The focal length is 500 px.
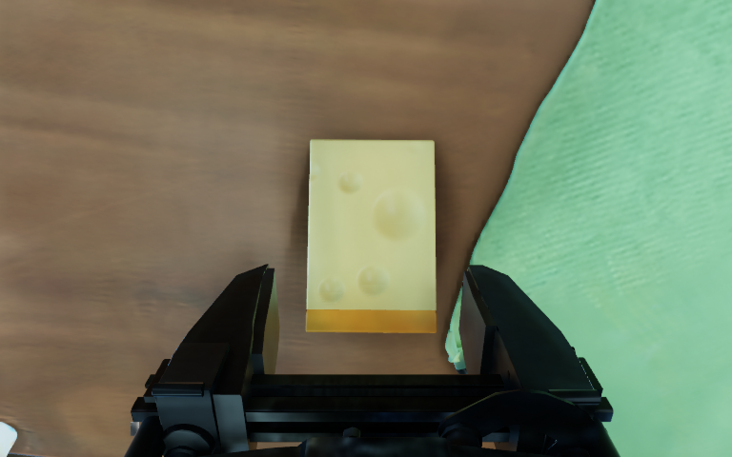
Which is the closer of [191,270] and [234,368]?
[234,368]

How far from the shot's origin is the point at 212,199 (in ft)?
0.51

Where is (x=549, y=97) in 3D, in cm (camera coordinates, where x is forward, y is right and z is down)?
(13.9, 5.1, -3.6)

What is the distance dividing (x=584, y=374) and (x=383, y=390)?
40 mm

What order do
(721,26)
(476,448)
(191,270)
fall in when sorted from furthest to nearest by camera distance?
(191,270), (721,26), (476,448)

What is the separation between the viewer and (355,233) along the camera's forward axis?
0.14 m

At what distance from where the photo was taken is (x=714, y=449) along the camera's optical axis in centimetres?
20.3

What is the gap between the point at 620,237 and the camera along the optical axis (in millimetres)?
160

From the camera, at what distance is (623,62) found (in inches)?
5.35

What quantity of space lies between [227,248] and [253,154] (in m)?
0.03

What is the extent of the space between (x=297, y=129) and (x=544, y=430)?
101 mm

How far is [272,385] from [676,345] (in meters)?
0.15

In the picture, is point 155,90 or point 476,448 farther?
point 155,90

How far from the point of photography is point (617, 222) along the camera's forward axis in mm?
157

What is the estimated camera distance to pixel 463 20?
0.437ft

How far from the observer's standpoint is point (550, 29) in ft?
0.44

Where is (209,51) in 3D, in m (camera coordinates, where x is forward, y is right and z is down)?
(0.137, -0.043, -0.048)

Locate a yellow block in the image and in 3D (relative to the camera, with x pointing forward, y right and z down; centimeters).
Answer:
[393,290], at (14.0, 0.8, 1.7)
